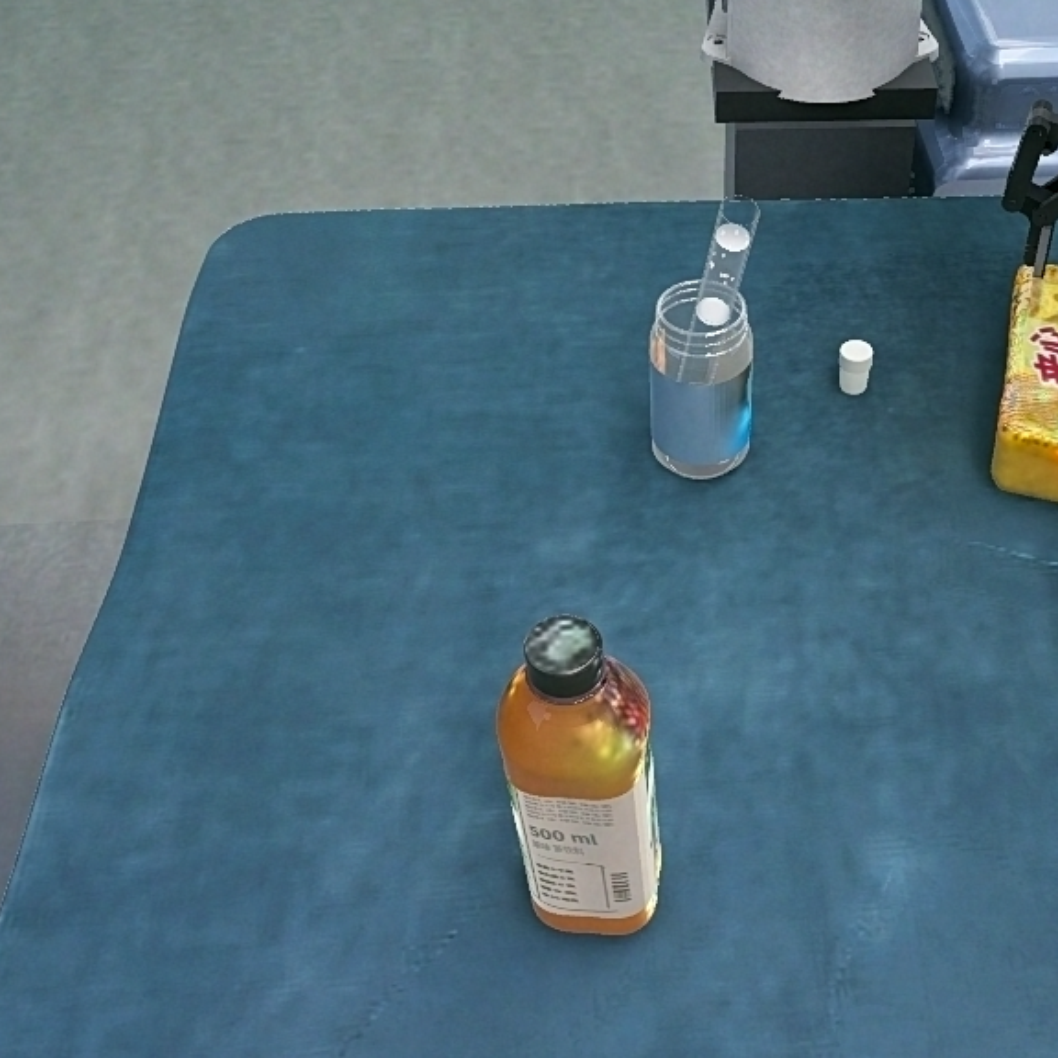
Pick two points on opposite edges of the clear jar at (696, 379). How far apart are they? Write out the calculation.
Real size ≈ 5.7 cm
Endpoints: (650, 379), (750, 379)
Size in the image = 750 − 650 = 100 px
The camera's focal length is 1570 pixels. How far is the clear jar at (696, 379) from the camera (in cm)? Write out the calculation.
Distance = focal length × real size / size in the image = 1570 × 5.7 / 100 = 89.5 cm
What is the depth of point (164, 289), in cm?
227.7
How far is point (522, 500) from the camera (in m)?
0.928
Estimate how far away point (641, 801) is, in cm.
65.5
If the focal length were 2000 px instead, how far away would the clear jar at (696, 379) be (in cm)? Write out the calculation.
Distance = focal length × real size / size in the image = 2000 × 5.7 / 100 = 114.0 cm
